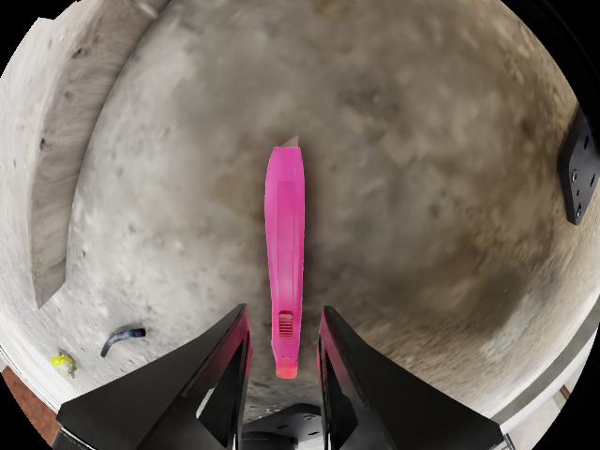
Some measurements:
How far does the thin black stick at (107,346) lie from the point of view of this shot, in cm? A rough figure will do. 13 centimetres
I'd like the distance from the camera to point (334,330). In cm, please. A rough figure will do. 7 centimetres
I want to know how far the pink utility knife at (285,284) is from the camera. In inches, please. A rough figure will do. 4 inches
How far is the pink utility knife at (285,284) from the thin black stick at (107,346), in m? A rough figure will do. 0.18 metres
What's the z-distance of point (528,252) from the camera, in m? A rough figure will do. 0.10 metres
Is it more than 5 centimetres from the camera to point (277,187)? yep
